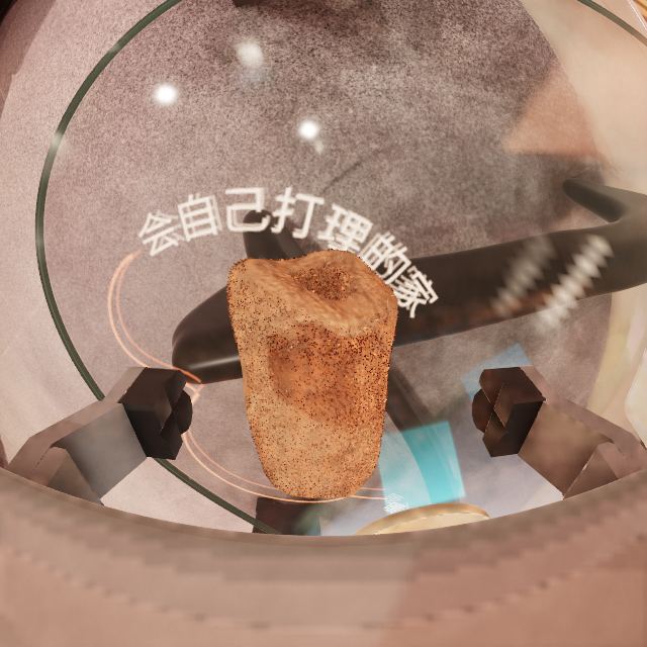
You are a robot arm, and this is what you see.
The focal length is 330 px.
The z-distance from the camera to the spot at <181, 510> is 98.6 centimetres.
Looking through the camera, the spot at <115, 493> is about 96.8 centimetres away.
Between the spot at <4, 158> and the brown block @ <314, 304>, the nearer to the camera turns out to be the brown block @ <314, 304>.
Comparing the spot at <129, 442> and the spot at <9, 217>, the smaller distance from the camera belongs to the spot at <129, 442>.
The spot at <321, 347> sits 15.9 centimetres from the camera.
